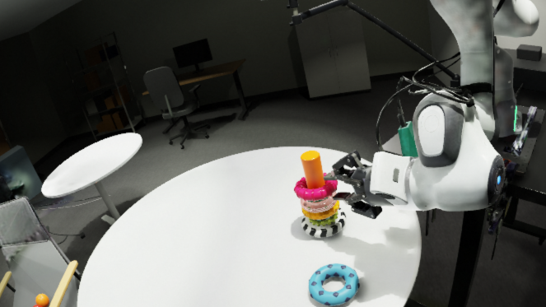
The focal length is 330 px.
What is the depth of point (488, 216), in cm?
188.0
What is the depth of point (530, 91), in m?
1.158
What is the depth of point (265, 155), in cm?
114.0
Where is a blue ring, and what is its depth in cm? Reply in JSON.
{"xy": [333, 297], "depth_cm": 54.5}
